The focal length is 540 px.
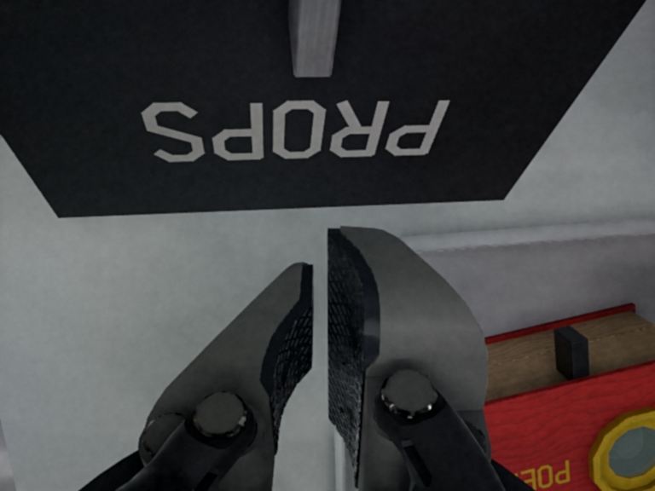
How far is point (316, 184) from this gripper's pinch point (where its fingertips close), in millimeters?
100

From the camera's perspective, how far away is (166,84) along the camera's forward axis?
0.554 ft

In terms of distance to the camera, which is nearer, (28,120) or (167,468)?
(167,468)

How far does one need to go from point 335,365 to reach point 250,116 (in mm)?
101

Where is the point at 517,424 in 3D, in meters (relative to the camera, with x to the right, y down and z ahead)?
(0.110, 0.104, 0.314)

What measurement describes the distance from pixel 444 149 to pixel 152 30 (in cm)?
11.7

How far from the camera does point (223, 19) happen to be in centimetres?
14.9

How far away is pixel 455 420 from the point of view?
0.074 meters

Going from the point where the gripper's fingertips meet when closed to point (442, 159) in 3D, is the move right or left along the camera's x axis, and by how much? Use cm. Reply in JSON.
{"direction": "right", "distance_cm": 4.8}

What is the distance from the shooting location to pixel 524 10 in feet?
0.516

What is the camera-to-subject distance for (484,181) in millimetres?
239

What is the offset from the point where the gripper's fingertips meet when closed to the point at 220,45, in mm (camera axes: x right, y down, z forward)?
(-30, -64, 24)

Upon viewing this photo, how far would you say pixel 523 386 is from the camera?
0.324 meters

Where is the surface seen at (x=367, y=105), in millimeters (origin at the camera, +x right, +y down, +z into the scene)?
(14, -48, 187)

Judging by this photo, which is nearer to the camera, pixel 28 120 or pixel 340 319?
pixel 340 319

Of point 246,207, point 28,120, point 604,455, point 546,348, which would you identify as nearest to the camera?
point 28,120

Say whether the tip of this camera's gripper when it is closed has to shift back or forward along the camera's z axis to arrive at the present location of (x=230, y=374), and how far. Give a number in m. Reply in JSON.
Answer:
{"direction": "back", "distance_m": 0.036}

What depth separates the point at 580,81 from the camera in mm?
187

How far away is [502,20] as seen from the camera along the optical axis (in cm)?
16.0

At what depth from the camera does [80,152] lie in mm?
193

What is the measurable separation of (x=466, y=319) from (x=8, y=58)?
14.6 centimetres

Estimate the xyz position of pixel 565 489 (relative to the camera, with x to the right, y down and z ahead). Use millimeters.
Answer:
(145, 150, 332)

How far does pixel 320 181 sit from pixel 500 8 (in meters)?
0.097

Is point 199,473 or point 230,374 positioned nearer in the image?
point 199,473

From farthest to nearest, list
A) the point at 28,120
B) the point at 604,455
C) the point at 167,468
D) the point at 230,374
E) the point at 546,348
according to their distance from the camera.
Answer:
1. the point at 546,348
2. the point at 604,455
3. the point at 28,120
4. the point at 230,374
5. the point at 167,468

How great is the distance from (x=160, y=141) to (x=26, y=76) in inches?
1.80

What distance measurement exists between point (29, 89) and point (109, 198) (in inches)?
2.46
